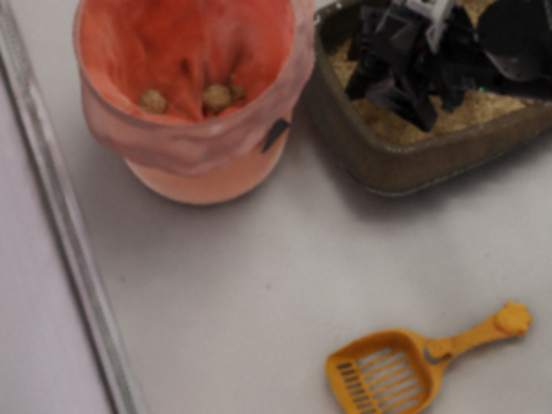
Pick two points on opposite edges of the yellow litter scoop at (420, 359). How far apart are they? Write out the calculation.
Real size ≈ 24.4 cm
Edges: (338, 401), (527, 306)
Size in the image = sqrt((527 - 338)^2 + (401 - 306)^2) = 212 px
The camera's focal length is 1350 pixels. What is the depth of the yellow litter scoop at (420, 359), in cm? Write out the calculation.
Depth = focal length * real size / size in the image = 1350 * 24.4 / 212 = 155.4 cm
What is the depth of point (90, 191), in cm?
161.8
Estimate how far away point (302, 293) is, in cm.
156.8
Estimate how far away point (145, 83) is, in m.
1.633
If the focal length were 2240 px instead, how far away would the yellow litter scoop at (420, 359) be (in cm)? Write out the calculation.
Depth = focal length * real size / size in the image = 2240 * 24.4 / 212 = 257.8 cm
